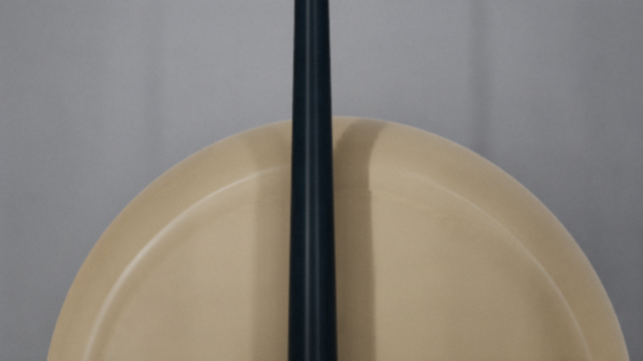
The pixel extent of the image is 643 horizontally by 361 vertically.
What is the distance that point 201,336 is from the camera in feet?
0.34

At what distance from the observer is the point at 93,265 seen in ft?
0.35

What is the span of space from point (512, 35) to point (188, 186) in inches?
5.21

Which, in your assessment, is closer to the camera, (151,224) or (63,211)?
(151,224)

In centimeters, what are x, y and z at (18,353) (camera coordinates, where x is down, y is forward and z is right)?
(5.4, 20.2, -9.5)

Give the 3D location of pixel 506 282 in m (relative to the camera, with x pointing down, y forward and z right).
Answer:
(0.016, 0.102, 0.029)

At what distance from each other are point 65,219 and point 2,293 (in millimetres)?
31

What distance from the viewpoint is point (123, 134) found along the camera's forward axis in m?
0.20

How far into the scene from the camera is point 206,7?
0.20m

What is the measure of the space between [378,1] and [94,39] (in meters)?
0.09

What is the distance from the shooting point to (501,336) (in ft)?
0.33

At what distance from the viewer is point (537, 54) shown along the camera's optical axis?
0.652 feet

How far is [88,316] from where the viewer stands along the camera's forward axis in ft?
0.34

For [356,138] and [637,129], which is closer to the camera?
[356,138]

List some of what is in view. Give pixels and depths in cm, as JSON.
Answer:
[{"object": "black brush", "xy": [312, 160], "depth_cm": 8.7}]

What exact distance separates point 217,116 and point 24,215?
0.07 meters

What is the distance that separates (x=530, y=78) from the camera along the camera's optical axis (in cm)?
19.9
